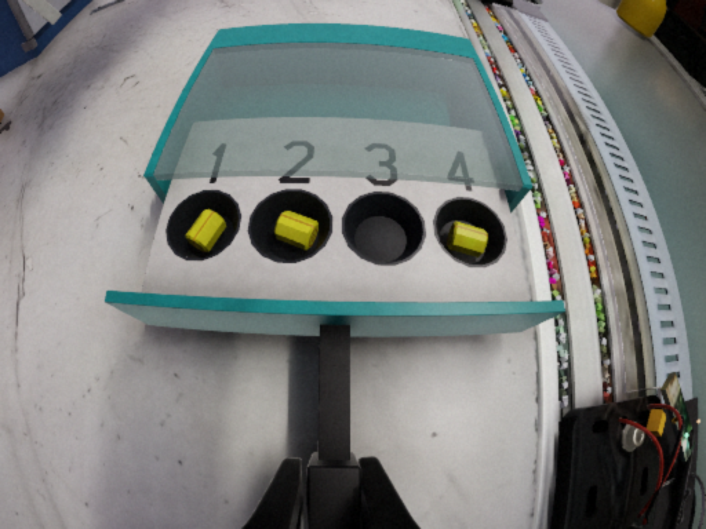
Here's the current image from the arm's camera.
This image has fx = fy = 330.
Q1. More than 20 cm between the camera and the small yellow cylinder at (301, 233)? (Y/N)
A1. N

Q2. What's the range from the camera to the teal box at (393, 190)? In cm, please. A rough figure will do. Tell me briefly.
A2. 12 cm.

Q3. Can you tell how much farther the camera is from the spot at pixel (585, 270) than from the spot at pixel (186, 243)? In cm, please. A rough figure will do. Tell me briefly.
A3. by 3 cm

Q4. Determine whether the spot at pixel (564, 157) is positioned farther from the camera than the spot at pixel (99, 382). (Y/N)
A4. Y

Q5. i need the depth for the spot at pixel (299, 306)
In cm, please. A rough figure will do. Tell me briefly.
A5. It's 9 cm away.

